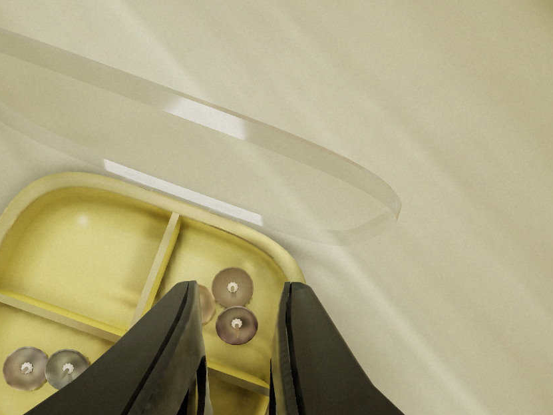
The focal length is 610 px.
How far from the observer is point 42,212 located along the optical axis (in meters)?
0.145

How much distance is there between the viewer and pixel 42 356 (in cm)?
14.4

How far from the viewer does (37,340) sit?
0.479 ft

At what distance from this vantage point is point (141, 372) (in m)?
0.065

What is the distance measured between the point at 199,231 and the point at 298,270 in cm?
2.7

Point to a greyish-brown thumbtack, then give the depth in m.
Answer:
(30, 367), 0.144 m

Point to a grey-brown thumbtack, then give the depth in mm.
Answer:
[239,289], 149 mm

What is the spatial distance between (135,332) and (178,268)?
0.075 metres

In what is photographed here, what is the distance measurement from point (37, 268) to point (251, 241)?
5.4 centimetres

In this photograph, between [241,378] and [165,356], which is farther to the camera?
[241,378]

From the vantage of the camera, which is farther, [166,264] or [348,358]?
[166,264]

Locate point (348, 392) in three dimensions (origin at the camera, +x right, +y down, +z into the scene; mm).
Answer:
(7, 19, 62)

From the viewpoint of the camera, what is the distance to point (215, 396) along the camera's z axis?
0.483 feet

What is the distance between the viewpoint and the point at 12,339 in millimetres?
146

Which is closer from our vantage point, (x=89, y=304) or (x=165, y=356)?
(x=165, y=356)

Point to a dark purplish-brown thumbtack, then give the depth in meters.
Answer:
(235, 322), 0.147 meters

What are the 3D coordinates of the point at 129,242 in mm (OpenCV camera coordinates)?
(-37, 9, 151)

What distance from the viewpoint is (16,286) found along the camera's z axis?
0.146 m

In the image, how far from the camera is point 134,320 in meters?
0.136

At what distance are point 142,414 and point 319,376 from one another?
0.063ft
